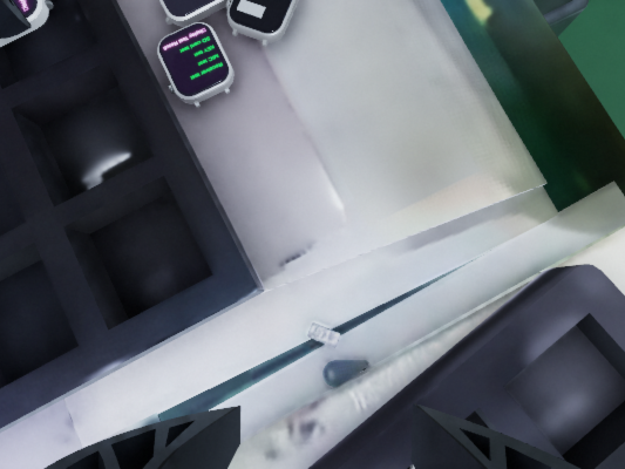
Out of the spot at pixel column 535, row 456 and the watch near column 195, row 76, the one further from the camera is the watch near column 195, row 76.
Out of the spot at pixel column 439, row 24 and the spot at pixel column 613, row 437, the one further from the camera is the spot at pixel column 439, row 24.
Straight-line distance, the watch near column 195, row 76 to the small rectangular block near column 319, row 330: 6.5 inches.
The vector from the spot at pixel column 257, row 119 to the spot at pixel column 287, row 168 has a length of 1.4 inches.
